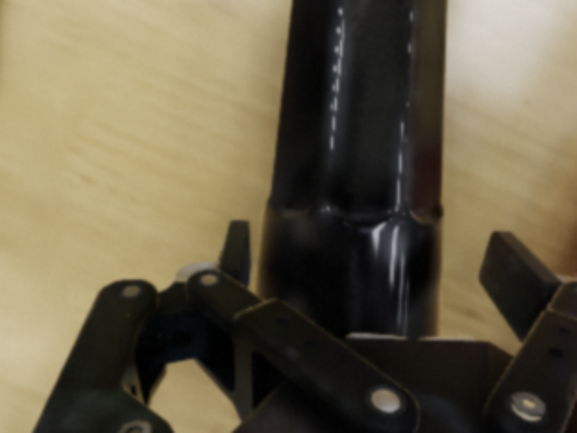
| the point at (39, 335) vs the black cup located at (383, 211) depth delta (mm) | 89 |
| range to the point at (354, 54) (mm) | 139 |
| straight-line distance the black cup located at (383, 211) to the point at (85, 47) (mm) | 145 |
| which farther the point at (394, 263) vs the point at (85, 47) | point at (85, 47) |
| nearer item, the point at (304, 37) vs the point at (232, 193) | point at (304, 37) |
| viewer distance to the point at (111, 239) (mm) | 215 |
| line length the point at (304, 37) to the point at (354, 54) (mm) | 20 |
